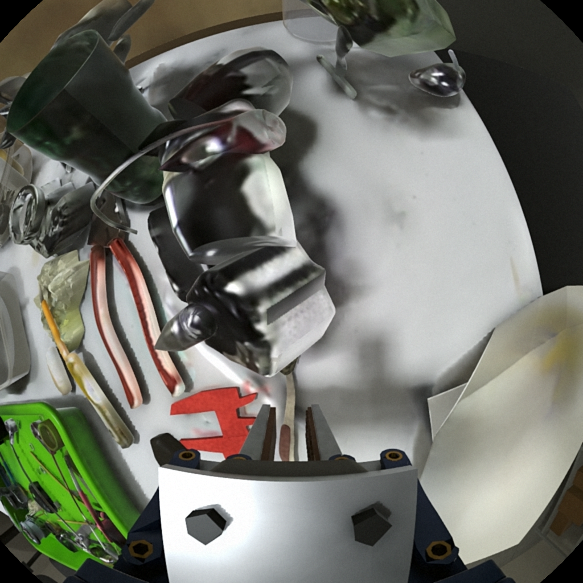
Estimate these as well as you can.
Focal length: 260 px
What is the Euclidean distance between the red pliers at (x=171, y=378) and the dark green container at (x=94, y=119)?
It's about 163 mm.

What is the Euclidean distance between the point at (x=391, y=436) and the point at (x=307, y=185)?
It's about 203 mm.

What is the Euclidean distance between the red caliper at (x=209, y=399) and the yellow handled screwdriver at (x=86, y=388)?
It's about 107 mm.

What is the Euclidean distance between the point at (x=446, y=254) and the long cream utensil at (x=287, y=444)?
It's about 183 mm.

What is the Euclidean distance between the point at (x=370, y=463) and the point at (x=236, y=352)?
It's about 71 mm.

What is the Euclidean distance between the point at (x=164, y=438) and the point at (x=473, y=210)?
It's about 315 mm.

